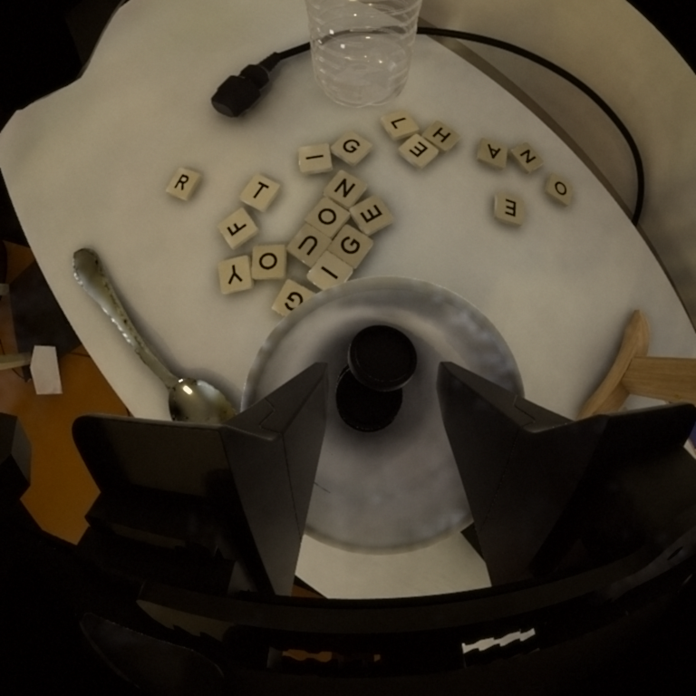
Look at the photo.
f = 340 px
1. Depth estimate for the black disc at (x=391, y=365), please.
156 millimeters
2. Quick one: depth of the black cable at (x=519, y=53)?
147 millimeters
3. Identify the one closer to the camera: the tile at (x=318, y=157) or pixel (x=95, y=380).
the tile at (x=318, y=157)
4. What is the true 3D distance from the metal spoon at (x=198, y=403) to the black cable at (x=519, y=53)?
316 millimeters
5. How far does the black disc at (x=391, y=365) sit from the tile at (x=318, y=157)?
132 millimeters
